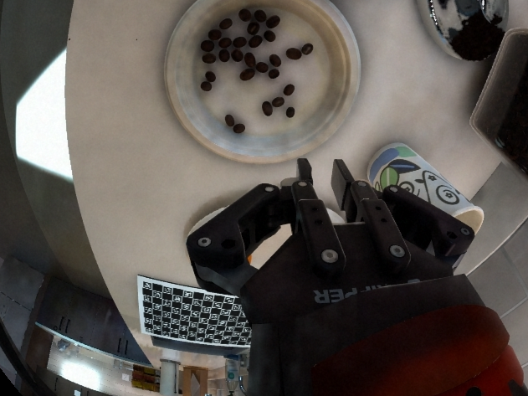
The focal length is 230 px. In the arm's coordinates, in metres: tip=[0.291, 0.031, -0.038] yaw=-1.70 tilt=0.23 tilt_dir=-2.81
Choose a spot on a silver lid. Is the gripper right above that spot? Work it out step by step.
Silver lid: at (464, 13)
Spot straight below the gripper: (308, 146)
Offset right in the image ≈ 0.134 m
Offset up in the image ≈ 0.140 m
Image right, in the arm's axes = (cos(yaw), sin(yaw)) = (cos(-1.70), sin(-1.70)) = (-0.129, -0.992)
Image up, in the arm's axes = (-sin(yaw), cos(yaw)) = (0.992, -0.129)
Move = offset right * image right + offset up * image up = 0.134 * (-0.129, -0.992) + 0.140 * (0.992, -0.129) = (0.122, -0.151) m
New position = tip + move = (0.291, 0.031) + (0.122, -0.151) = (0.413, -0.120) m
Length of the move = sqrt(0.122^2 + (-0.151)^2) = 0.194 m
Lined up (within 0.02 m)? 0.194 >= 0.02, so no
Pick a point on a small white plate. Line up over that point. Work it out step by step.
Small white plate: at (309, 11)
Spot straight below the gripper: (308, 146)
Offset right in the image ≈ -0.006 m
Offset up in the image ≈ 0.111 m
Image right, in the arm's axes = (cos(yaw), sin(yaw)) = (cos(-1.70), sin(-1.70)) = (-0.129, -0.992)
Image up, in the arm's axes = (-sin(yaw), cos(yaw)) = (0.992, -0.129)
Move = offset right * image right + offset up * image up = -0.006 * (-0.129, -0.992) + 0.111 * (0.992, -0.129) = (0.111, -0.008) m
New position = tip + move = (0.291, 0.031) + (0.111, -0.008) = (0.402, 0.023) m
Length of the move = sqrt(0.111^2 + (-0.008)^2) = 0.111 m
Lined up to begin with (within 0.02 m)? 0.111 >= 0.02, so no
